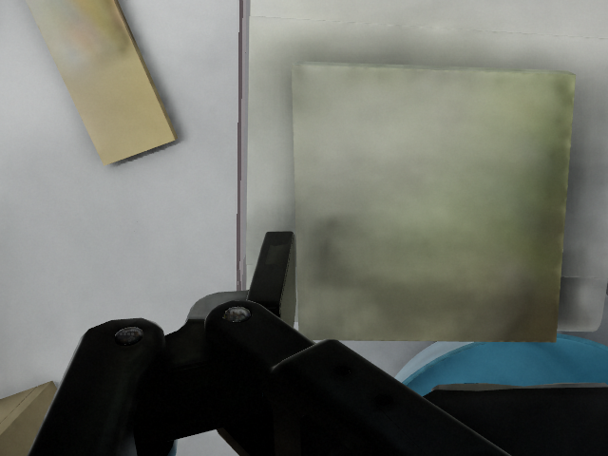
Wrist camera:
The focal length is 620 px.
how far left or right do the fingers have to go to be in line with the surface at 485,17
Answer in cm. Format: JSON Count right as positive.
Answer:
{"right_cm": 1.2}
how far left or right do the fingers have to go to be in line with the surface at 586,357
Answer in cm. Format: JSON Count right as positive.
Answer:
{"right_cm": 9.5}
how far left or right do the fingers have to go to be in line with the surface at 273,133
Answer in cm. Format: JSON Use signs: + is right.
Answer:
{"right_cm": -4.9}
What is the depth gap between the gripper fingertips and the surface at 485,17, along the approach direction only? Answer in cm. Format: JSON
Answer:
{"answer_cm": 2.7}
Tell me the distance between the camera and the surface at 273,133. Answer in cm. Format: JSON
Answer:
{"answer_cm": 17.8}
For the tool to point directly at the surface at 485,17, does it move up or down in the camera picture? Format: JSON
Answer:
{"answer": "up"}
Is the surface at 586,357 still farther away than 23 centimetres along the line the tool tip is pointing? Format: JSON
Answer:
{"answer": false}
